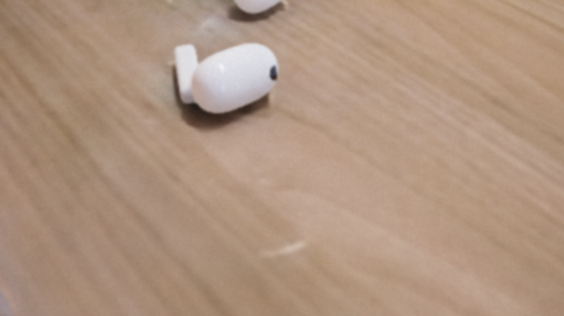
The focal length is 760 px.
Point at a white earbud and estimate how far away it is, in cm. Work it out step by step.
Location: (251, 79)
Endpoints: (177, 79), (276, 77)
Span in pixels = sqrt((276 - 177)^2 + (79 - 77)^2) = 99 px
True span ≈ 2.8 cm
Distance from the camera = focal length * true span / span in pixels = 760 * 2.8 / 99 = 21.5 cm
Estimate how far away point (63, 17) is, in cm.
25.0
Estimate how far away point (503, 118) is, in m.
0.204
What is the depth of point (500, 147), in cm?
19.4
